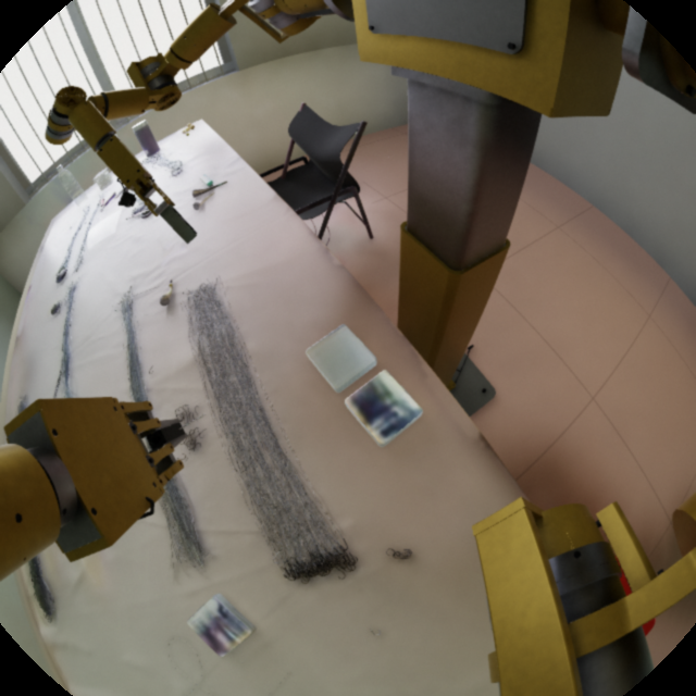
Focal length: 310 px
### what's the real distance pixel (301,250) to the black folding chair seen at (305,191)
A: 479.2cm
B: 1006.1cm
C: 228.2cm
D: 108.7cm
D

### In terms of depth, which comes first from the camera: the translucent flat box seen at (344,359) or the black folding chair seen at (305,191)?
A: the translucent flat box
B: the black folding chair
A

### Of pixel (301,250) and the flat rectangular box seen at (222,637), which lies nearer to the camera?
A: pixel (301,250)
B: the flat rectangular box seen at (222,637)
B

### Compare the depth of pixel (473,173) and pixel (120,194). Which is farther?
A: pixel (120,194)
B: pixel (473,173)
A

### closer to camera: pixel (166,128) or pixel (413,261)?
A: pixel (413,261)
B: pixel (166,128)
A

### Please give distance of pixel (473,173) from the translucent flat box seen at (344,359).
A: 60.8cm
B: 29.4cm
B

